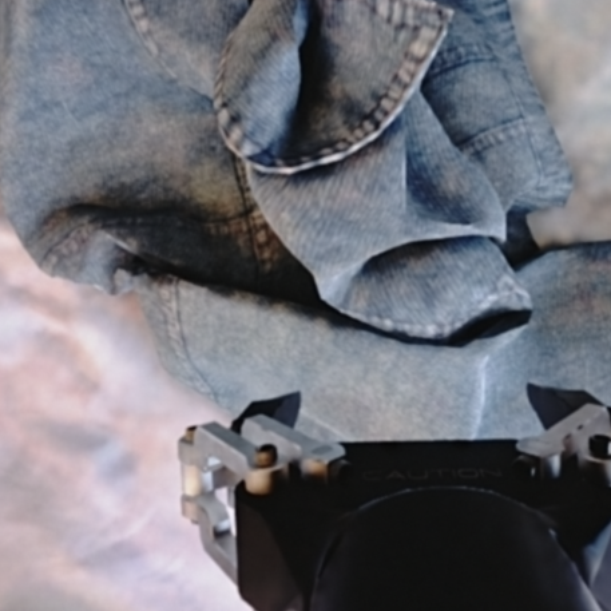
(1) how much the gripper must go left-right, up-down and front-back for touching the spot at pixel (20, 90)? [centimetres]
Solution: Left: 22.4 centimetres, up: 15.6 centimetres, forward: 5.2 centimetres.
